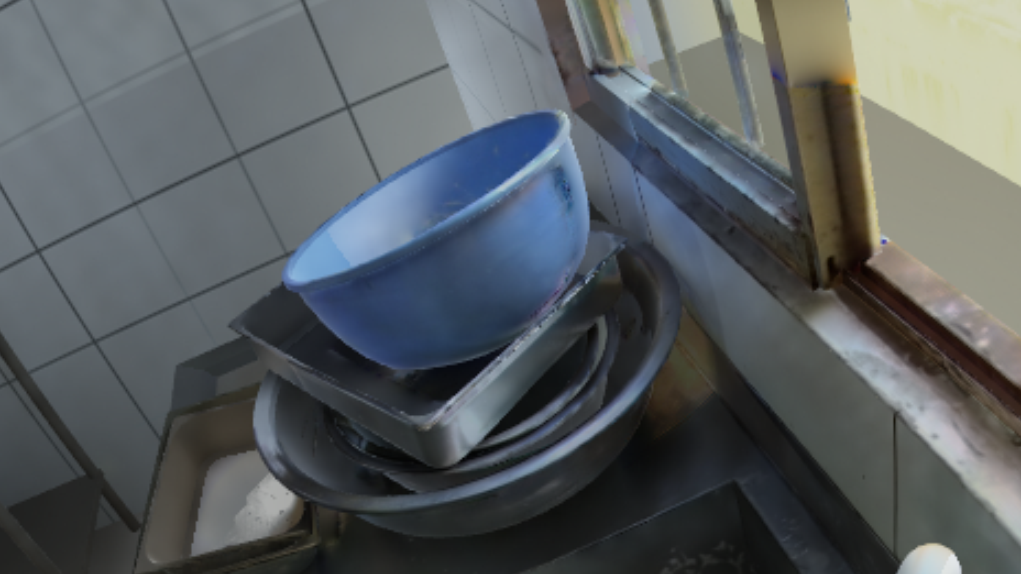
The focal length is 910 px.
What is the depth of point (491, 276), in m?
0.745
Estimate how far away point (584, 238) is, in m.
0.824
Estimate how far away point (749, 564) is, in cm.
88.3
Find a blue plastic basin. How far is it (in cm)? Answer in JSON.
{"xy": [366, 273], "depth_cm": 72.7}
